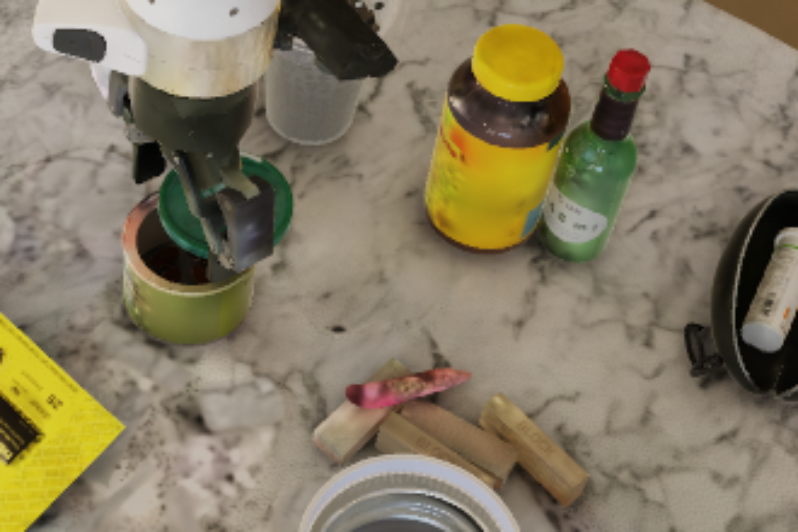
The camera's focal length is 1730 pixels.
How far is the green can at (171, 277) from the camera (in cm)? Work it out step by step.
Actual size ≈ 9.9 cm
Endpoints: (121, 239), (239, 328)
Apparent size = sqrt((239 - 121)^2 + (328 - 239)^2) = 148 px
Distance from the camera = focal length * actual size / apparent size = 1730 * 9.9 / 148 = 115.7 cm
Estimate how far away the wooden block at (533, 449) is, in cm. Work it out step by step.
Actual size ≈ 7.8 cm
Endpoints: (486, 403), (580, 494)
Apparent size = sqrt((580 - 486)^2 + (494 - 403)^2) = 131 px
Distance from the camera = focal length * actual size / apparent size = 1730 * 7.8 / 131 = 103.0 cm
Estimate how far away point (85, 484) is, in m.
1.038
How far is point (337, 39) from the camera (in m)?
0.968
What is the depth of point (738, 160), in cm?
125.5
